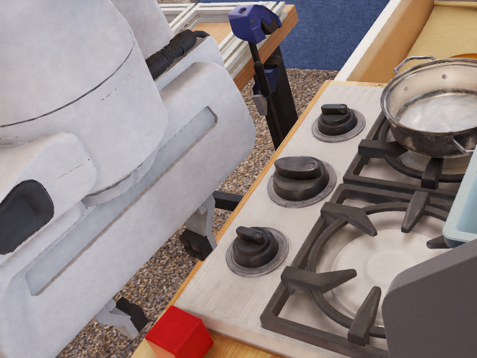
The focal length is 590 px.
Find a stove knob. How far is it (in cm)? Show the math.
Position in the image: (258, 254)
Endpoints: (232, 246), (278, 248)
Span in pixels = sqrt((278 - 232)^2 + (248 - 246)^2) = 46 px
True span: about 3.5 cm
Depth = focal length * true span / span in pixels = 590 * 3.5 / 46 = 44.9 cm
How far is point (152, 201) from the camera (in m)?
0.33
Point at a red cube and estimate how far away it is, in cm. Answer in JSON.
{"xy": [188, 339], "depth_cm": 38.9}
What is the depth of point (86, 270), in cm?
30.6
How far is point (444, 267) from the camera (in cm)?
21.0
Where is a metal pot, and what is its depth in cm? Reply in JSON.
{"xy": [430, 116], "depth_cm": 48.4}
